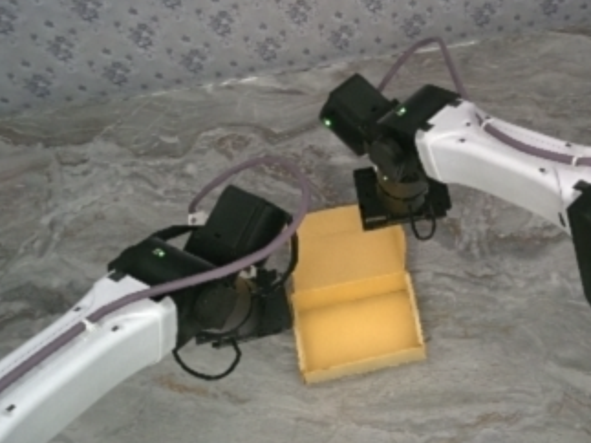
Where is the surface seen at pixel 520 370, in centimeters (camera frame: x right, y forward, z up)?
(27.3, 93.8, -18.1)

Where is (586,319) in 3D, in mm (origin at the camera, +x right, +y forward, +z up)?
(366, 961, -124)

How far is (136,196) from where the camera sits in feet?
3.840

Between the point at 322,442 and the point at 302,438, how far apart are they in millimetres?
24

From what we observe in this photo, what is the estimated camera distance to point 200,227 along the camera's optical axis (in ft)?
2.316

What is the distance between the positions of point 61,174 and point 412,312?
567mm

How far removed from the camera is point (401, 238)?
100.1 centimetres

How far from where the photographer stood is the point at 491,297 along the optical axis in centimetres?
99.8

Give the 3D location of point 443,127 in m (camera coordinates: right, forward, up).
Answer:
(0.128, 0.673, 0.081)

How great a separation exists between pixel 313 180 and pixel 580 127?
40.4 centimetres

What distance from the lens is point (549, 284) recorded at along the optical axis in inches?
39.18

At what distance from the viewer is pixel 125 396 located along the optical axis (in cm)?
100.1

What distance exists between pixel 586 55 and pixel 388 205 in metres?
0.557

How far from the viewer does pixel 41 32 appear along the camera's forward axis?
46.93 inches

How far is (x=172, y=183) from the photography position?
1.175 metres

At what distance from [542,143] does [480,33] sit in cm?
72.3

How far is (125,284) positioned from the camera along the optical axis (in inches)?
24.30
